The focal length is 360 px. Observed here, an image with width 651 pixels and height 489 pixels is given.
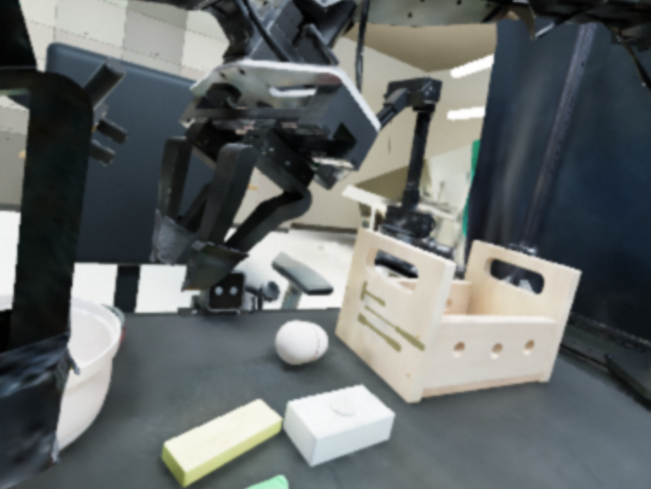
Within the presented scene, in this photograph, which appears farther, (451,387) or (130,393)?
(451,387)

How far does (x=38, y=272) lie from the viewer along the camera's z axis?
63mm

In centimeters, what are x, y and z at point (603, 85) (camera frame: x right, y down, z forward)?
(47.1, -28.2, 66.8)

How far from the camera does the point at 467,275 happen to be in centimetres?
51.7

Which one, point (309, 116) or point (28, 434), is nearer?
point (28, 434)

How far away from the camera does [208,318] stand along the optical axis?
0.397 metres

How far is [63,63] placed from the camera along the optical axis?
0.698 meters

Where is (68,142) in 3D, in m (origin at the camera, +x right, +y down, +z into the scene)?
(-0.048, -0.019, 0.061)

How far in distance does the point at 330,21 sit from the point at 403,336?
0.850 ft

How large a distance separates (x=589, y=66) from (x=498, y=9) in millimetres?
593

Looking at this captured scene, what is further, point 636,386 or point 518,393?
point 636,386

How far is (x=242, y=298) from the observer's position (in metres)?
0.420

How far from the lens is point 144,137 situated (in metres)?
0.828

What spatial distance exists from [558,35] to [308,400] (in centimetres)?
85.7

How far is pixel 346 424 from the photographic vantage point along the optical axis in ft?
0.833

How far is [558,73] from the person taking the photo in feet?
2.437

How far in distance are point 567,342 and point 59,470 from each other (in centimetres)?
57.7
